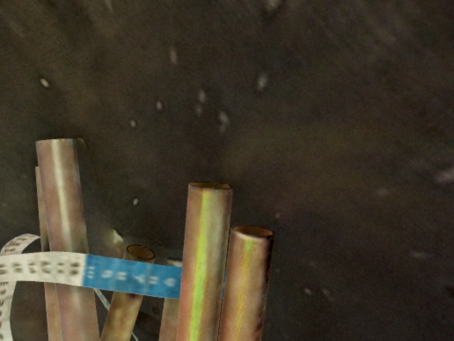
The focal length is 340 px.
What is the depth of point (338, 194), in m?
0.105
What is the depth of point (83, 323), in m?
0.185
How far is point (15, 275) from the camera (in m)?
0.188
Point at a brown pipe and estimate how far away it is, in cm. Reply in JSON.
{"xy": [61, 190], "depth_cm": 17.6}
